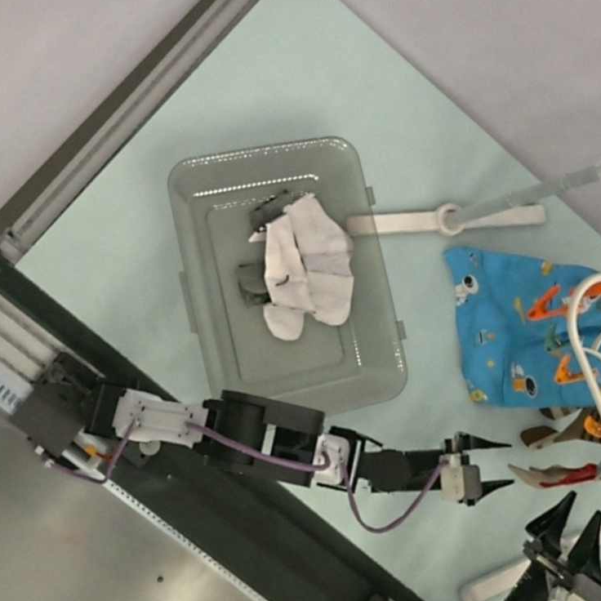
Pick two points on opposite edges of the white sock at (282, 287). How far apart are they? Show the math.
Real size ≈ 19.6 cm
Edges: (266, 223), (296, 338)
Size in pixels = √((296 − 266)² + (338 − 223)²) = 119 px
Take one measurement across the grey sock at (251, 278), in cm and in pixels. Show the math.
Real size ≈ 6.6 cm
Edges: (249, 263), (255, 304)
Size in pixels = √((255 − 249)² + (304 − 263)²) = 41 px
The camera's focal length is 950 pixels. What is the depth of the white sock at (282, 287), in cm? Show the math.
Depth = focal length × real size ÷ size in pixels = 950 × 19.6 ÷ 119 = 156.5 cm
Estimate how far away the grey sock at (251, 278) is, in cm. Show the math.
Depth = focal length × real size ÷ size in pixels = 950 × 6.6 ÷ 41 = 152.9 cm
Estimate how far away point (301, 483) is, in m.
1.097
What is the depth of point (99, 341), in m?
1.460
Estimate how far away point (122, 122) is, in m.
1.526
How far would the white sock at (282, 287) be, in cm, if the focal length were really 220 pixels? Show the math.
Depth = focal length × real size ÷ size in pixels = 220 × 19.6 ÷ 119 = 36.2 cm
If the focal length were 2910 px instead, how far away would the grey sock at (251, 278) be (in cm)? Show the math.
Depth = focal length × real size ÷ size in pixels = 2910 × 6.6 ÷ 41 = 468.4 cm
